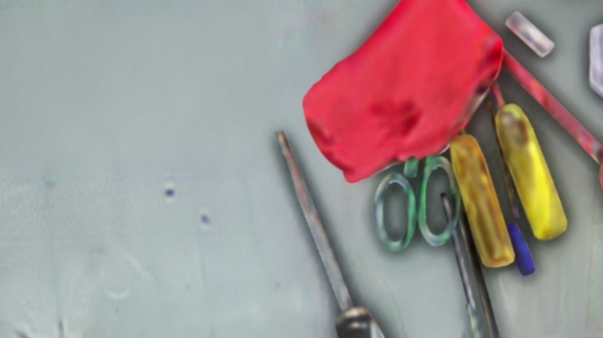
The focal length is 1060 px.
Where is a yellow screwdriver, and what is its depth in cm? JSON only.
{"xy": [519, 147], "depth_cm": 60.5}
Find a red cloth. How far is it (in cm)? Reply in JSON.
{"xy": [408, 82], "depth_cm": 62.7}
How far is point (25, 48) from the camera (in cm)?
70.6
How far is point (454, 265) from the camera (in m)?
0.61
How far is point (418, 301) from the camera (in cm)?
61.5
